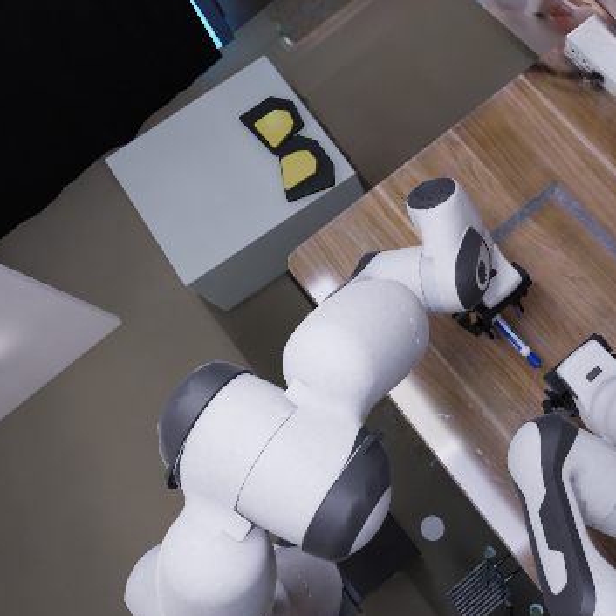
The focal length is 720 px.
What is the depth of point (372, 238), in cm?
131.4
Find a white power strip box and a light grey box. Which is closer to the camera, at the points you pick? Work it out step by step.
White power strip box: pixel (615, 60), depth ≈ 129.6 cm
Light grey box: pixel (267, 163), depth ≈ 202.3 cm
Depths: 129.6 < 202.3
Answer: white power strip box
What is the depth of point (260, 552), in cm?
61.9
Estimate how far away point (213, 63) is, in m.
2.474
